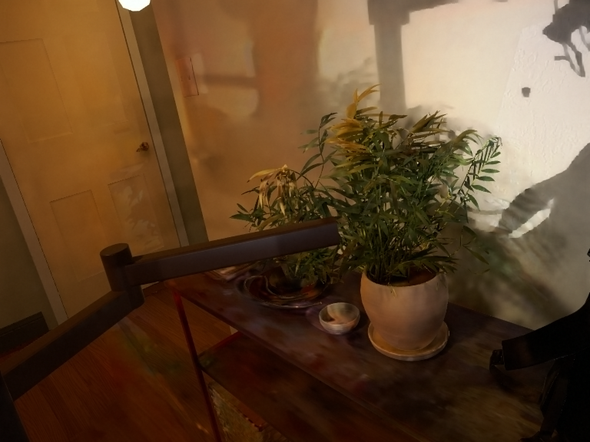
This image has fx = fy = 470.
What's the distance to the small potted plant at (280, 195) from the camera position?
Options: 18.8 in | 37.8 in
37.8 in

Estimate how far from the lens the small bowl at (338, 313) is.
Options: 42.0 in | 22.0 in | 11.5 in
42.0 in

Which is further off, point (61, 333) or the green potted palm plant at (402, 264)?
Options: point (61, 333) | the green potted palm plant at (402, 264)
the green potted palm plant at (402, 264)

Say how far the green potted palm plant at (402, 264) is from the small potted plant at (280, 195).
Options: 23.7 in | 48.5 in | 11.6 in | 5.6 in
11.6 in

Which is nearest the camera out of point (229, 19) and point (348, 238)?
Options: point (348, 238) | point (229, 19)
point (348, 238)

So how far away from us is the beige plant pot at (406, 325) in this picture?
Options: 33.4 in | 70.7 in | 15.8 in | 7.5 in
33.4 in

